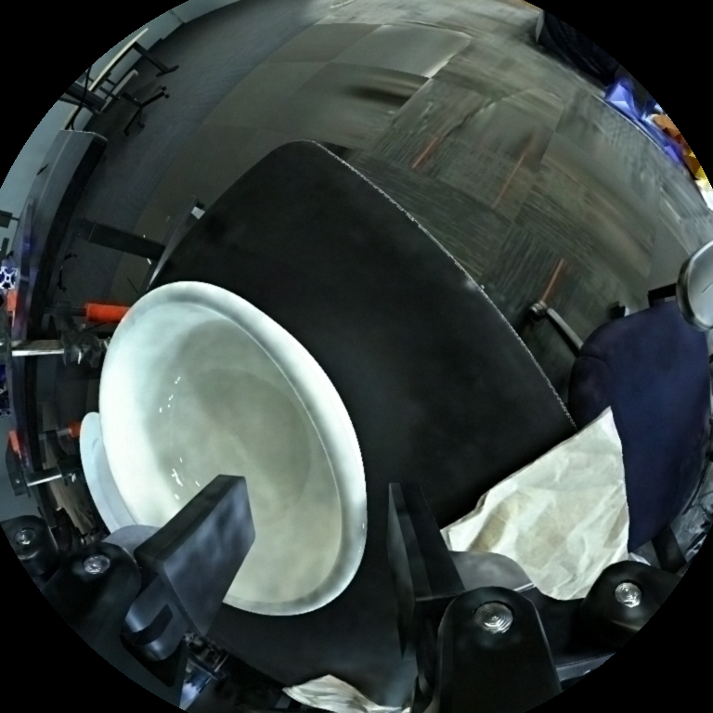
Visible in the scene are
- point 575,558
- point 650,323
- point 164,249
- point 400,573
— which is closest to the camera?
point 400,573

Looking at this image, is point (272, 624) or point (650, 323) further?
point (650, 323)

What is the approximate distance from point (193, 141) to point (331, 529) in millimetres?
1936

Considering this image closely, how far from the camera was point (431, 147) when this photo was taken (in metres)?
0.775

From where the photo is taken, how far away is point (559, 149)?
0.646 metres

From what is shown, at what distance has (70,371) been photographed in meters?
0.235

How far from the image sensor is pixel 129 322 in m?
0.078

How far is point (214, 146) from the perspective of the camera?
1.012m

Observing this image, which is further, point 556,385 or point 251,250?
point 556,385

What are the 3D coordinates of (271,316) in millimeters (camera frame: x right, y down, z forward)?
(-43, -20, 132)

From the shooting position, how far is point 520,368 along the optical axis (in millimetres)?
105

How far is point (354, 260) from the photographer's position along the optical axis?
12.1 centimetres

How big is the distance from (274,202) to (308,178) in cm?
2.4

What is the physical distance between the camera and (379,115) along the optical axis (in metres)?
0.813

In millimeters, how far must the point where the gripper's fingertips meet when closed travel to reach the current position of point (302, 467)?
61

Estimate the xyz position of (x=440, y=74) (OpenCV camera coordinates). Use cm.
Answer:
(39.6, -132.7, 73.5)

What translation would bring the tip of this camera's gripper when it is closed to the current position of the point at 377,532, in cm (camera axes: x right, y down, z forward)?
(2.2, 5.2, 5.9)

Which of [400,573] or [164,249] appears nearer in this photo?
[400,573]

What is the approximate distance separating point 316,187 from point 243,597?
19.8cm

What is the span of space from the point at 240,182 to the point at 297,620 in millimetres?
320

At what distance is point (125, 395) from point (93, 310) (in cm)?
25.9

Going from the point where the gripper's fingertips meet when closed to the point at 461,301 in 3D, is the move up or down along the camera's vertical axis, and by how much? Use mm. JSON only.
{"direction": "up", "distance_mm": 65}

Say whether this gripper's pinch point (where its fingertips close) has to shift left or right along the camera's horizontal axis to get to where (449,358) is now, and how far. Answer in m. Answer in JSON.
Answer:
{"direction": "right", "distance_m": 0.051}

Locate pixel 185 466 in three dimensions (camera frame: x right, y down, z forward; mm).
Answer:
(-96, 62, 122)

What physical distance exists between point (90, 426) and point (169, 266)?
19.8cm

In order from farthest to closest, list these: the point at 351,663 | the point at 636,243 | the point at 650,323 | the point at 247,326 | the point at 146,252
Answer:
the point at 146,252 > the point at 636,243 > the point at 650,323 > the point at 351,663 > the point at 247,326

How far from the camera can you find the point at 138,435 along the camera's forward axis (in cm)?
10.4
